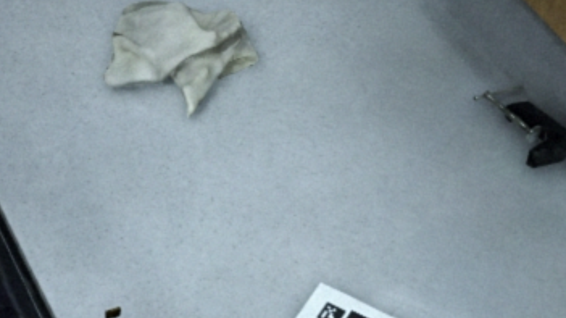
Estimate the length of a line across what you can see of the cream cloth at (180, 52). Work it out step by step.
Real size ≈ 16.2 cm
Opposite edges: (116, 27), (233, 73)
Apparent size = √((233 - 116)² + (73 - 27)²) = 126 px
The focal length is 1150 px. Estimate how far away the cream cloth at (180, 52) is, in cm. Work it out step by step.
Depth = focal length × real size / apparent size = 1150 × 16.2 / 126 = 147.9 cm
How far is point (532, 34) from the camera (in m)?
1.334
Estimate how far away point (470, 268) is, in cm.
123.0
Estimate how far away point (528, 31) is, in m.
1.340
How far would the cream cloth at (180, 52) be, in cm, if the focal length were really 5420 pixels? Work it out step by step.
Depth = focal length × real size / apparent size = 5420 × 16.2 / 126 = 696.9 cm
